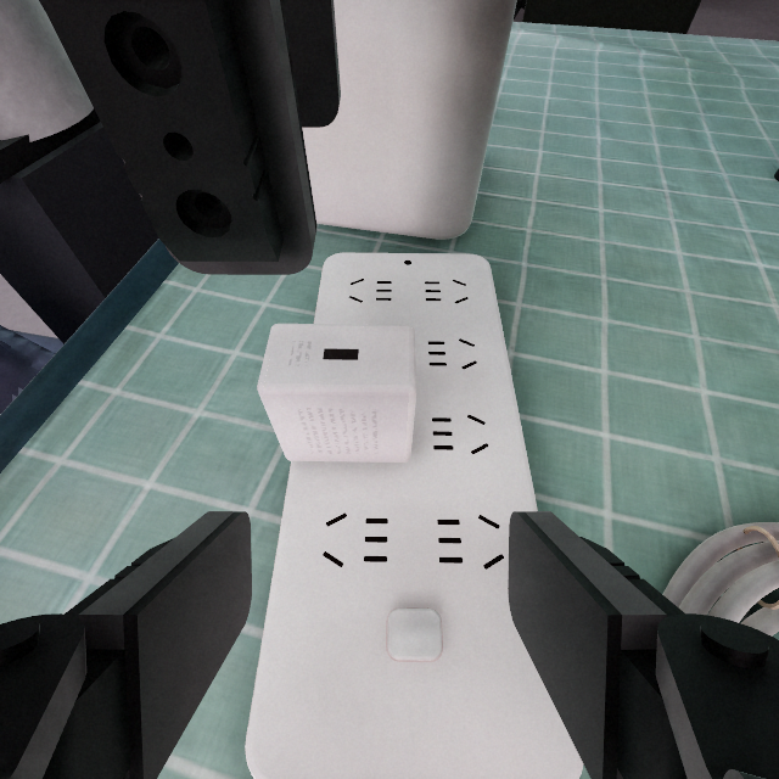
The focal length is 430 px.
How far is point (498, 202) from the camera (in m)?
0.317
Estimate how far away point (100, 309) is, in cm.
25.3
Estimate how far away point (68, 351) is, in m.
0.234
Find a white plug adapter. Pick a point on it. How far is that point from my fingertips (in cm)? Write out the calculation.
Where the fingertips would meet: at (379, 568), depth: about 8.2 cm
White plug adapter: at (374, 402), depth: about 13.0 cm
Forward = object depth - fingertip depth = 13.0 - 8.2 = 4.8 cm
Right of the fingertips: about -0.3 cm
Down from the fingertips: about -3.0 cm
Distance = sqrt(forward^2 + right^2 + down^2) = sqrt(4.8^2 + (-0.3)^2 + (-3.0)^2) = 5.7 cm
